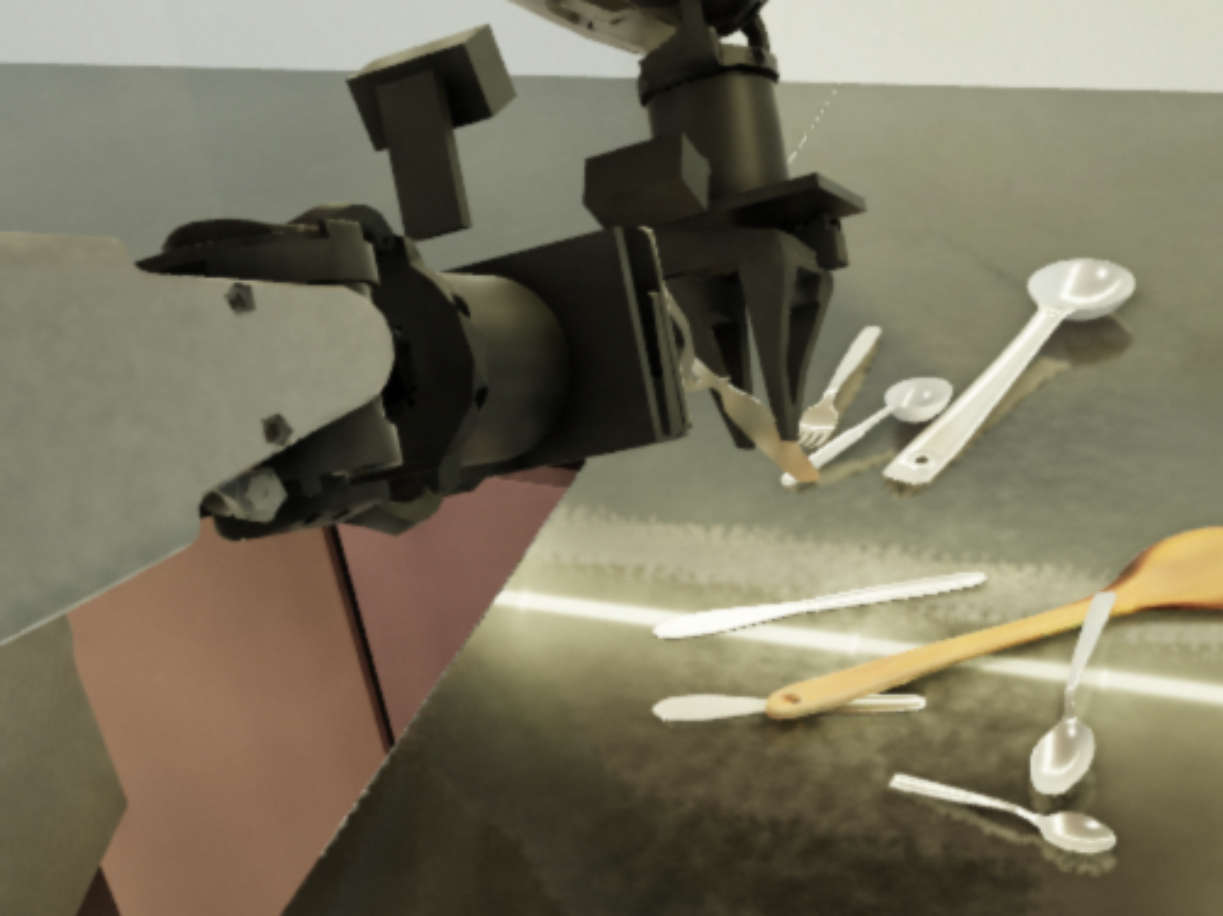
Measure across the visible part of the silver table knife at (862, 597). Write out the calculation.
Real size: about 19.0 cm
Edges: (653, 632), (985, 577)
Size in the image = sqrt((985 - 653)^2 + (632 - 577)^2) = 337 px
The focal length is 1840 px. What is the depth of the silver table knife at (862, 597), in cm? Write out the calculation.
Depth = focal length * real size / size in the image = 1840 * 19.0 / 337 = 103.7 cm
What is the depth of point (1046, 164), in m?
1.465
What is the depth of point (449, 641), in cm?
141.6
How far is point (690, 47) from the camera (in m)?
0.771
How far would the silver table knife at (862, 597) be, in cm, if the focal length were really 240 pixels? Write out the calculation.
Depth = focal length * real size / size in the image = 240 * 19.0 / 337 = 13.5 cm
